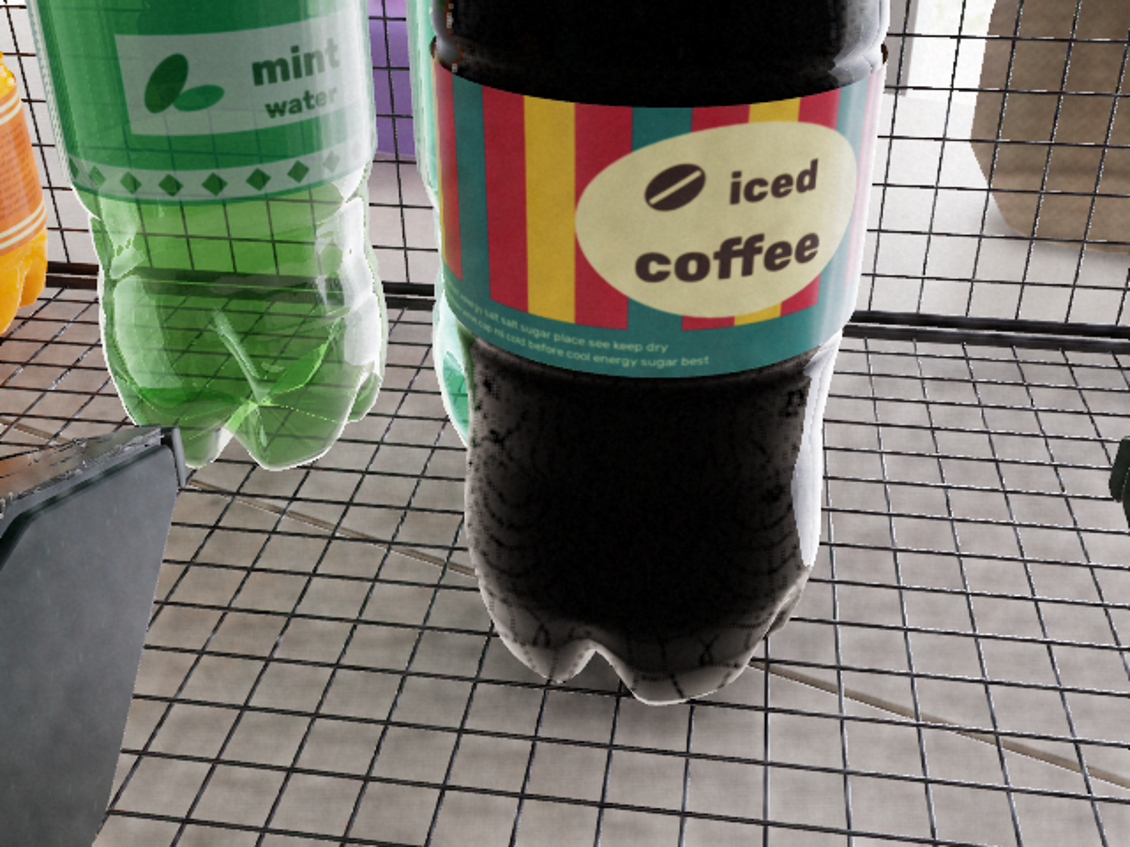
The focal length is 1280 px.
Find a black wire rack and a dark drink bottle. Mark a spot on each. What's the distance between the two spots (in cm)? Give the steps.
Black wire rack: pixel (1072, 329), depth: about 33.6 cm
Dark drink bottle: pixel (687, 473), depth: about 18.5 cm
Offset in the image plane: about 12.0 cm
Depth offset = 33.6 - 18.5 = 15.1 cm
Distance = sqrt(offset in the image plane^2 + depth offset^2) = sqrt(12.0^2 + 15.1^2) = 19.3 cm
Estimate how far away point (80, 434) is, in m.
0.313
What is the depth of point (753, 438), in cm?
18.5
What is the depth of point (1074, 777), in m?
0.214
